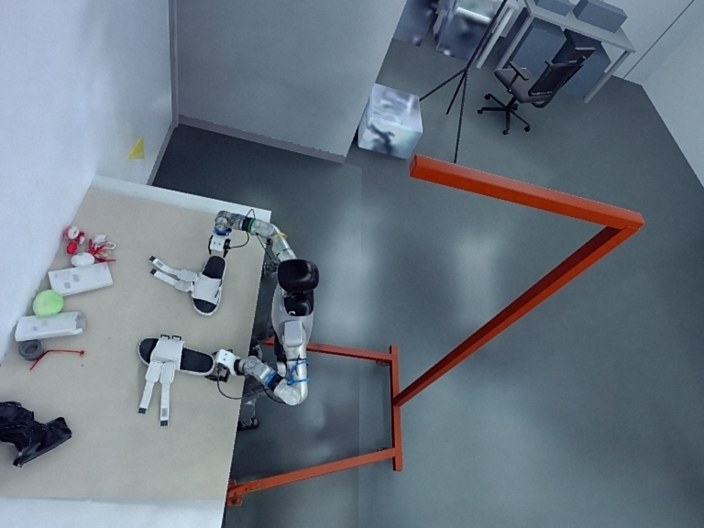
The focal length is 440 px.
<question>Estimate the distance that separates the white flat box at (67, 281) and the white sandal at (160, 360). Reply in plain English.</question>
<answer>A string stretched from the white flat box at (67, 281) to the white sandal at (160, 360) would measure 0.47 m.</answer>
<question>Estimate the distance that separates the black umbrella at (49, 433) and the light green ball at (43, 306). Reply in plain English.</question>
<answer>A string stretched from the black umbrella at (49, 433) to the light green ball at (43, 306) would measure 0.44 m.</answer>
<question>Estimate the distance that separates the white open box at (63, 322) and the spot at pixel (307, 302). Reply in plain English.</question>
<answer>A string stretched from the white open box at (63, 322) to the spot at pixel (307, 302) would measure 0.84 m.</answer>
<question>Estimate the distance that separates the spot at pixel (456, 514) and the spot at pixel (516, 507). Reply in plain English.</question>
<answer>A string stretched from the spot at pixel (456, 514) to the spot at pixel (516, 507) would measure 0.38 m.</answer>
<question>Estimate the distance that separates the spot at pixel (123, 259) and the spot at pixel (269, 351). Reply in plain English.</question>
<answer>A string stretched from the spot at pixel (123, 259) to the spot at pixel (269, 351) would measure 1.04 m.</answer>
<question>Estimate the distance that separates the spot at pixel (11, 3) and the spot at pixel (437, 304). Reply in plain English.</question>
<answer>A string stretched from the spot at pixel (11, 3) to the spot at pixel (437, 304) would measure 2.64 m.</answer>
